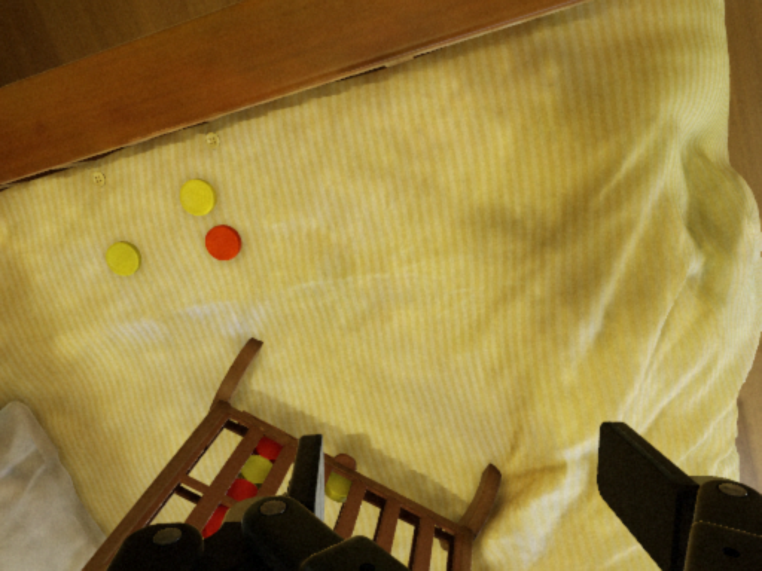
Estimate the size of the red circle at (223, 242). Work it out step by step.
Actual span ~ 3.2 cm
Endpoints: (210, 229), (236, 255)
Apparent span = sqrt((236 - 210)**2 + (255 - 229)**2) = 37 px
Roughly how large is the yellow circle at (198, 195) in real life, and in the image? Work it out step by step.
Actual span ~ 3.2 cm
Endpoints: (198, 178), (198, 215)
Apparent span = 215 - 178 = 37 px
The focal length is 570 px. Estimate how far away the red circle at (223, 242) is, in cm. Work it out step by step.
Distance from the camera = focal length * actual span / apparent span = 570 * 3.2 / 37 = 49.3 cm
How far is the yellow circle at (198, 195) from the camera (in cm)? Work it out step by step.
Distance from the camera = focal length * actual span / apparent span = 570 * 3.2 / 37 = 49.3 cm
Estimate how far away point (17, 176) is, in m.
0.418
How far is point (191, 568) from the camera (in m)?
0.098
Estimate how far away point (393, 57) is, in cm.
35.2
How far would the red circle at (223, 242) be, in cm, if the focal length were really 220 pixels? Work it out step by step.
Distance from the camera = focal length * actual span / apparent span = 220 * 3.2 / 37 = 19.0 cm
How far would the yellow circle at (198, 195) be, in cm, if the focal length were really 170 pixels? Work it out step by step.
Distance from the camera = focal length * actual span / apparent span = 170 * 3.2 / 37 = 14.7 cm
